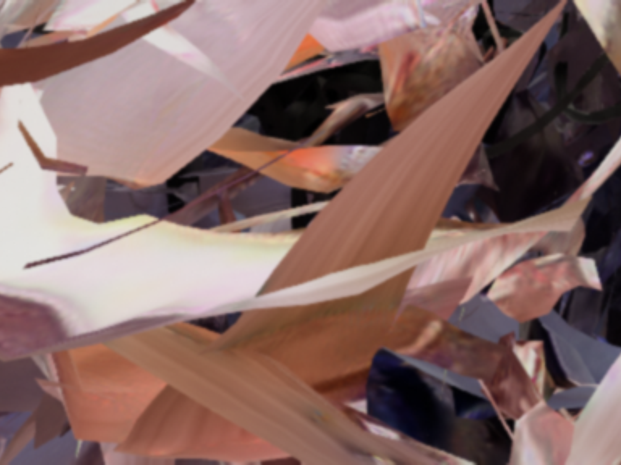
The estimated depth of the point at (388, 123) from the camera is 875 millimetres.
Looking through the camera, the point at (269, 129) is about 875 millimetres away.
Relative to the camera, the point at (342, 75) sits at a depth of 850 millimetres.
